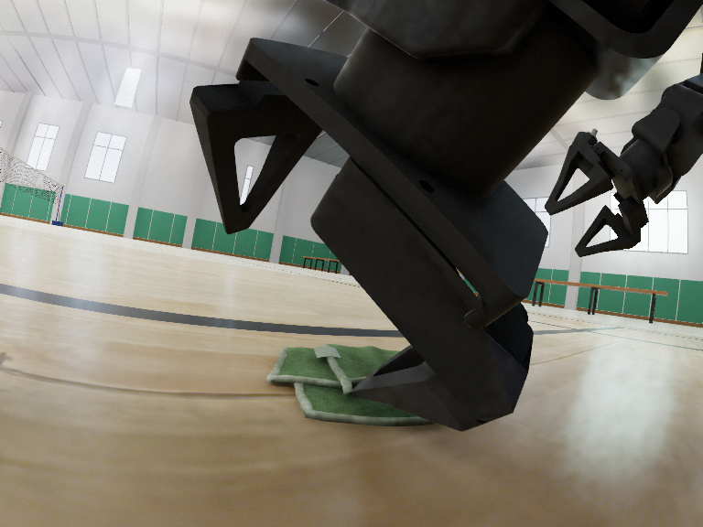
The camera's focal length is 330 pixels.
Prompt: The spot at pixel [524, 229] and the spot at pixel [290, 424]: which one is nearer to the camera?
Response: the spot at pixel [524, 229]

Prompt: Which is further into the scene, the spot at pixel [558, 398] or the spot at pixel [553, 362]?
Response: the spot at pixel [553, 362]

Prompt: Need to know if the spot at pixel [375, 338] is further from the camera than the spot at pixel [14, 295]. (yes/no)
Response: yes

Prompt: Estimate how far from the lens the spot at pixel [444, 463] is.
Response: about 9.6 centimeters

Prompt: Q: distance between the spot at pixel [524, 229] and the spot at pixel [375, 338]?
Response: about 25.9 centimeters

